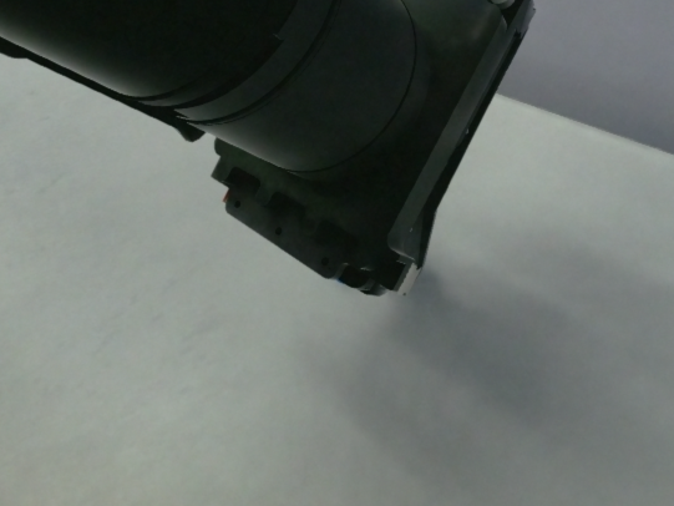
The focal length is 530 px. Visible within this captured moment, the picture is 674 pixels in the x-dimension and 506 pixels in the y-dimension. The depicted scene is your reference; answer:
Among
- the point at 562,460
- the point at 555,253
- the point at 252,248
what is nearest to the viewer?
the point at 562,460

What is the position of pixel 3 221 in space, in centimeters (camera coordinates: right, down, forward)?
(-19.2, -1.9, 32.0)

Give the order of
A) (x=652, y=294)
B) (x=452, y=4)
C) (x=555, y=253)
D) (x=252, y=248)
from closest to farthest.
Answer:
1. (x=452, y=4)
2. (x=652, y=294)
3. (x=555, y=253)
4. (x=252, y=248)

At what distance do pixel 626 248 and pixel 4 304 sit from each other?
30.6cm

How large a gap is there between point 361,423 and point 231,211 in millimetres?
97

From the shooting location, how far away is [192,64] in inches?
3.58

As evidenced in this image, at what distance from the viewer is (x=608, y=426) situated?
198 millimetres

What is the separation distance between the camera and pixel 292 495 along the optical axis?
19.5 cm

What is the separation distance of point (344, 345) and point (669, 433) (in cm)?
12.8

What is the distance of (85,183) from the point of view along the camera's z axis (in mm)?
338

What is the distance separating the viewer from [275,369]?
231mm

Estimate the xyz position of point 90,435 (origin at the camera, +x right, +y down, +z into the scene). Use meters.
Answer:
(-0.096, 0.071, 0.221)

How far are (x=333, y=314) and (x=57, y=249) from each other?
0.159m

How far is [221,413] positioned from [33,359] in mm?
94

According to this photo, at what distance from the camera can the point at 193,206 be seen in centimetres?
31.2

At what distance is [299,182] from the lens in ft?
0.512

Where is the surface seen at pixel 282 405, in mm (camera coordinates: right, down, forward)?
(-21, 60, 220)

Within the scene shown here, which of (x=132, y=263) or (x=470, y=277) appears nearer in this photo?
(x=470, y=277)

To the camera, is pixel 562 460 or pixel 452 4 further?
pixel 562 460

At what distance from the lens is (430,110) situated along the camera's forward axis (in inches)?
5.41

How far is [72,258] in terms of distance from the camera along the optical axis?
0.292m

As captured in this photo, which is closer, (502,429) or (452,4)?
(452,4)

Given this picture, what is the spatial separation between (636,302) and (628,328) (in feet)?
0.052
